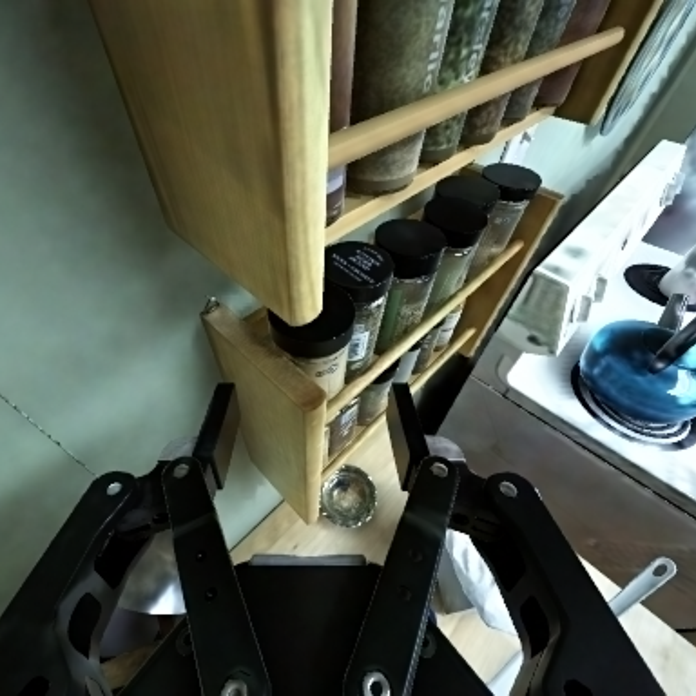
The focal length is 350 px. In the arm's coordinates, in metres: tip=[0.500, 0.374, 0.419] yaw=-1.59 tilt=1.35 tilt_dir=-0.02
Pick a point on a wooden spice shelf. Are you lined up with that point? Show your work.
Wooden spice shelf: pixel (301, 405)
Where the gripper would land if lowered vertically: (314, 567)
Offset right in the image ≈ -0.005 m
Offset up in the image ≈ 0.005 m
Image right, in the arm's axes = (cos(yaw), sin(yaw)) = (cos(-1.59), sin(-1.59)) = (-0.019, -1.000)
Image up, in the arm's axes = (-sin(yaw), cos(yaw)) = (1.000, -0.019)
Move = offset right × image right + offset up × image up = -0.005 × (-0.019, -1.000) + 0.005 × (1.000, -0.019) = (0.005, 0.005) m
Target = tip + move = (0.500, 0.374) + (0.005, 0.005) = (0.505, 0.379) m
Length of the move = √(0.005² + 0.005²) = 0.007 m
Lined up (within 0.02 m)? 0.007 < 0.02, so yes
